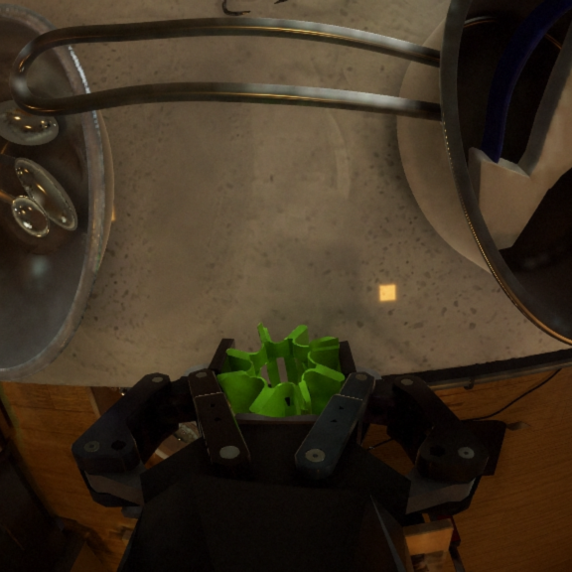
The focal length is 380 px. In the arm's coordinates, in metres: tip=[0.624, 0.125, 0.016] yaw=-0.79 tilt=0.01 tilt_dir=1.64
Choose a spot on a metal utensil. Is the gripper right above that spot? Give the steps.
Metal utensil: at (25, 130)
Spot straight below the gripper: (287, 334)
Error right in the image ≈ -0.160 m
Error up in the image ≈ 0.134 m
Image right, in the arm's axes = (cos(yaw), sin(yaw)) = (cos(-0.79), sin(-0.79)) = (0.704, -0.710)
Image up, in the arm's axes = (-sin(yaw), cos(yaw)) = (0.710, 0.704)
Move = error right × image right + error up × image up = -0.160 × (0.704, -0.710) + 0.134 × (0.710, 0.704) = (-0.017, 0.208) m
Target = tip + move = (0.624, 0.125) + (-0.017, 0.208) = (0.607, 0.333) m
Length of the move = √((-0.017)² + 0.208²) = 0.209 m
Lined up (within 0.02 m)? 0.209 ≥ 0.02, so no
